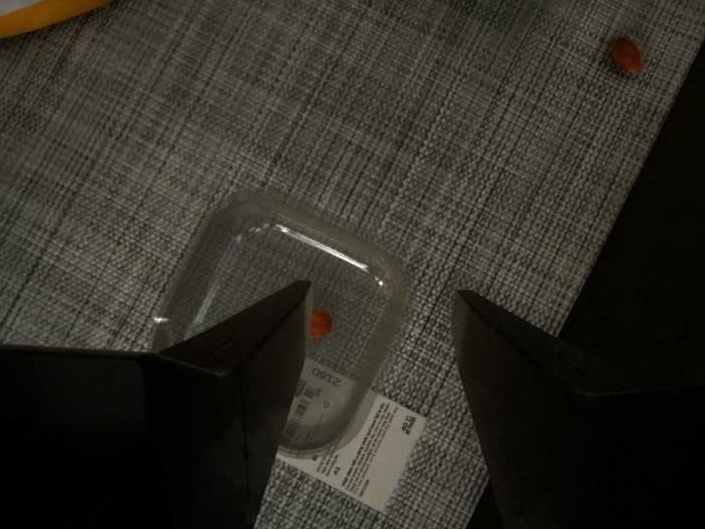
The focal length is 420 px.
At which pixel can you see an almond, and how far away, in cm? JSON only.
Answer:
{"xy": [623, 47], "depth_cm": 19.0}

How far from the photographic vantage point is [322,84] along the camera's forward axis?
19.9 cm

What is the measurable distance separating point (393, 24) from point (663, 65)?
12.7 cm

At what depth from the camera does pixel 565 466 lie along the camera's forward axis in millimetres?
60

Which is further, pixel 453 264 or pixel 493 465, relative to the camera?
pixel 453 264

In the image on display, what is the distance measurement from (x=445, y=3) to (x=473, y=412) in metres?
0.19

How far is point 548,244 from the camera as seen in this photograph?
0.624ft

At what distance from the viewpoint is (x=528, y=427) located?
7.0 centimetres

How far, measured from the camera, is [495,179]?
0.634ft

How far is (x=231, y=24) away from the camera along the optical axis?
0.20 metres

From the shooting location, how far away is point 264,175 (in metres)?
0.20

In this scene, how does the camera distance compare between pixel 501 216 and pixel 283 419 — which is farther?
pixel 501 216

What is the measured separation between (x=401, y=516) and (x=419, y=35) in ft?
0.72

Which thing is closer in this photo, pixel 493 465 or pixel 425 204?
pixel 493 465

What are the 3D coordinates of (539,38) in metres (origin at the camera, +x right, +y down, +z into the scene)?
(0.088, -0.106, 0.197)

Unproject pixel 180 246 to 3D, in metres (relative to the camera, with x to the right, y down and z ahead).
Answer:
(-0.079, -0.008, 0.196)

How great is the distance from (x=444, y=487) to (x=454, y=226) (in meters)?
0.12

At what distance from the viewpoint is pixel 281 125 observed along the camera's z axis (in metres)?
0.20
